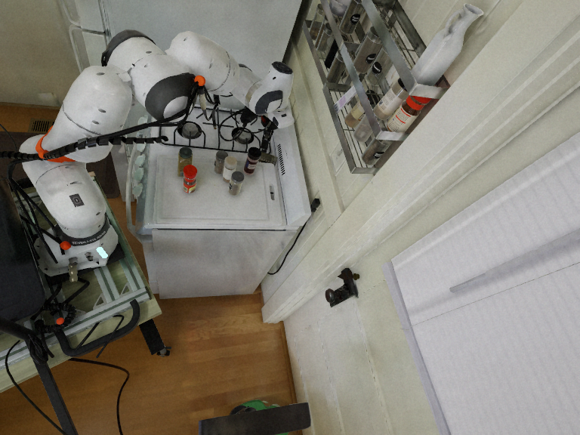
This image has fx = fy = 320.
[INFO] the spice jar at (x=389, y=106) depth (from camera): 70.8 centimetres
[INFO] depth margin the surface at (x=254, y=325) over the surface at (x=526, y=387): 133.9 centimetres
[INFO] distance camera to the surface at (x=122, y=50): 64.4 centimetres
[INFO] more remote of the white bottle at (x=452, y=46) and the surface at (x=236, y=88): The surface at (x=236, y=88)
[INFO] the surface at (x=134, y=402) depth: 158.9 centimetres
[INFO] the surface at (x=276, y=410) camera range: 50.8 centimetres
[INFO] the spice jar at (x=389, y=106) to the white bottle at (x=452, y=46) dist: 17.3 centimetres
